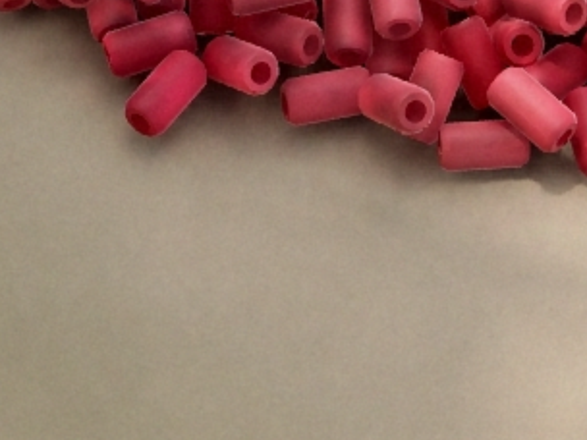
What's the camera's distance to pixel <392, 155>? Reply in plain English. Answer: 484 mm or so.
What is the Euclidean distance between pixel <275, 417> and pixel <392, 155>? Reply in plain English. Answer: My estimate is 39 mm.
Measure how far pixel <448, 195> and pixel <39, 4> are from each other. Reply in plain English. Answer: Around 55 mm, point to point.
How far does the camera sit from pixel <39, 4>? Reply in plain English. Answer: Depth: 491 mm.
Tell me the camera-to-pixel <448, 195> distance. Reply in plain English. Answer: I'd estimate 481 mm.
